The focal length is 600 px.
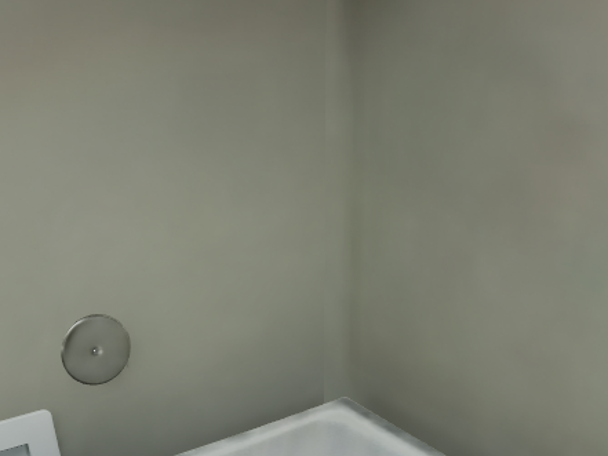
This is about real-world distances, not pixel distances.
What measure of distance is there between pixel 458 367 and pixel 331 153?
0.400 metres

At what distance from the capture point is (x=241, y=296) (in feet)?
3.062

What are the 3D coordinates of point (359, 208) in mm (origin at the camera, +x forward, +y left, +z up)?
(941, -87, 31)

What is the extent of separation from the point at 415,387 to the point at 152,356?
40.4 centimetres

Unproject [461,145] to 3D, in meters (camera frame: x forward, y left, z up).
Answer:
(0.764, -0.206, 0.111)

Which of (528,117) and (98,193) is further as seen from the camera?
(98,193)

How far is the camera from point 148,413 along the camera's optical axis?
0.857m

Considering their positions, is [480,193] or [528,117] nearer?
[528,117]

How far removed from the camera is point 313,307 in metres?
1.031

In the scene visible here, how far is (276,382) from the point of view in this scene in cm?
100.5

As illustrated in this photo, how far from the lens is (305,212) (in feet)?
3.232

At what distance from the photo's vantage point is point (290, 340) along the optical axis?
101.0cm

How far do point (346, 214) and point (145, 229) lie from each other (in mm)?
329

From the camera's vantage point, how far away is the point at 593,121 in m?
0.607

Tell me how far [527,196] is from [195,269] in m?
0.480

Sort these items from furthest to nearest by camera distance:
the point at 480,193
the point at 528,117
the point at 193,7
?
the point at 193,7
the point at 480,193
the point at 528,117

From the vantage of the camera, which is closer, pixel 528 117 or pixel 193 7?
pixel 528 117

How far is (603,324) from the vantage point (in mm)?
623

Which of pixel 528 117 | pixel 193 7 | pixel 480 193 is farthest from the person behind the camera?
pixel 193 7

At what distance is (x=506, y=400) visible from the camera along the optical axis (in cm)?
74.6

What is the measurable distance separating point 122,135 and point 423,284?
472 mm

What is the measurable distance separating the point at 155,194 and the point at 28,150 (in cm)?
19.2

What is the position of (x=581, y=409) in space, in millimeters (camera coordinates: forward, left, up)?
(653, -341, -218)
